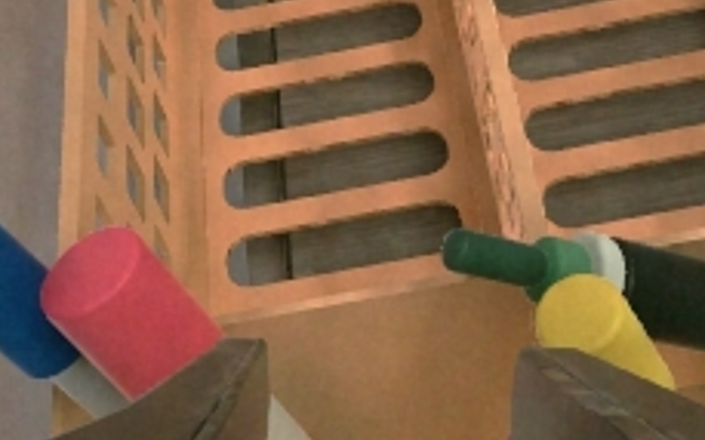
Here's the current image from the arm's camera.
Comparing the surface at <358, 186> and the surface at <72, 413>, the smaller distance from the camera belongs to the surface at <72, 413>.
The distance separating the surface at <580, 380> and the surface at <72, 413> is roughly 11.6 centimetres.
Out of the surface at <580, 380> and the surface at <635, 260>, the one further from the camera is the surface at <635, 260>.
